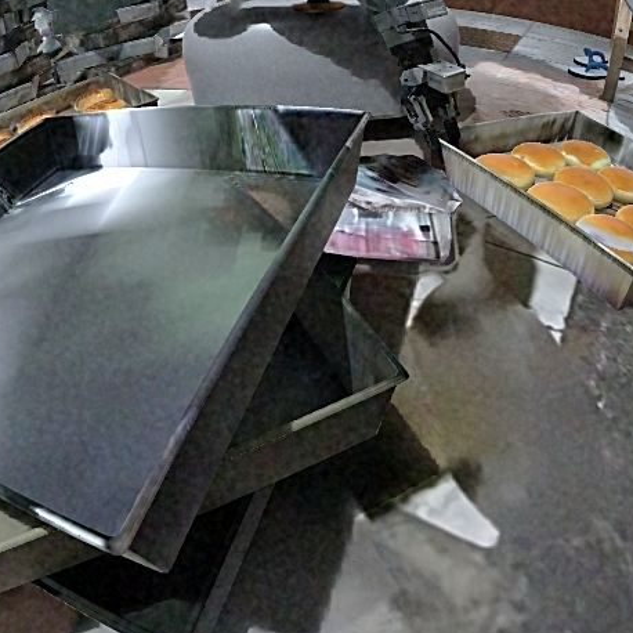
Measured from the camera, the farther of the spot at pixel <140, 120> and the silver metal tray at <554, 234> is the silver metal tray at <554, 234>.
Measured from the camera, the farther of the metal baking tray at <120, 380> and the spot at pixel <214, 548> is the spot at pixel <214, 548>.
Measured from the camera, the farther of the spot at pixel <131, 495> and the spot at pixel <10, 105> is the spot at pixel <10, 105>.
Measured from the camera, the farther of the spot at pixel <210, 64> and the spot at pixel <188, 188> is the spot at pixel <210, 64>.
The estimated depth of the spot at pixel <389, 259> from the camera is 24.0 inches.
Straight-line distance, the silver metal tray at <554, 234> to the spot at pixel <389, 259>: 8.8 inches.
